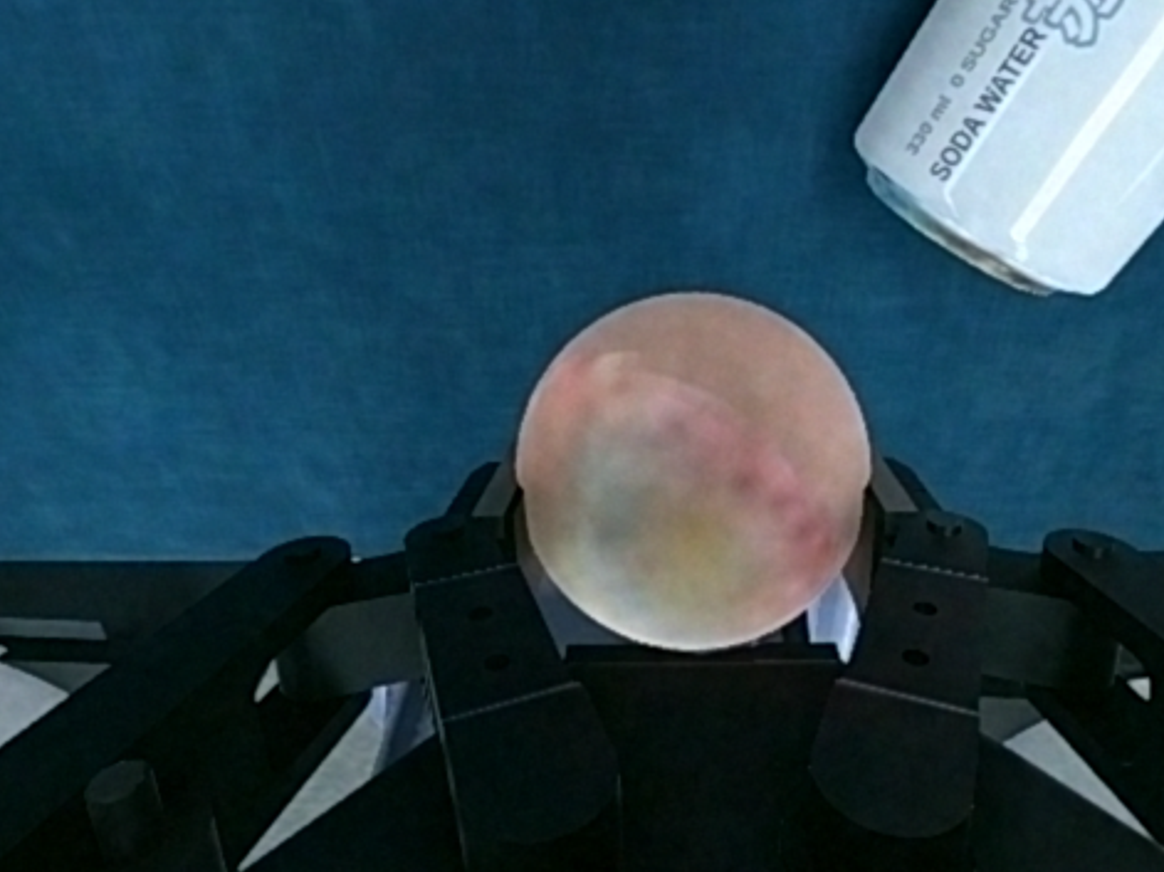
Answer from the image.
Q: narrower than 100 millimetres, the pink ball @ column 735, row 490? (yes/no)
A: yes
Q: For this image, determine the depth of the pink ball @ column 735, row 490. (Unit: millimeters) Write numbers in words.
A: one hundred nine millimetres
